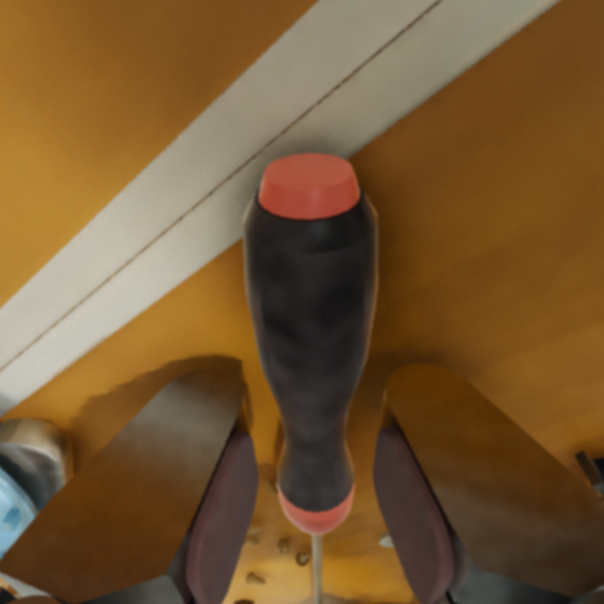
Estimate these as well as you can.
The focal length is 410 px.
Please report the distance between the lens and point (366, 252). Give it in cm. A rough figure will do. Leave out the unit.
7
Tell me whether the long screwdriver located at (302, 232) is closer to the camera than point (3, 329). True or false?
true
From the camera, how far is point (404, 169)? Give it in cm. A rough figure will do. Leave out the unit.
8
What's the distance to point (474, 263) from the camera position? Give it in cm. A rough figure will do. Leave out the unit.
9
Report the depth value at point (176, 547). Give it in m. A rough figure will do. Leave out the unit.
0.07
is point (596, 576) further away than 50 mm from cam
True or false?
true
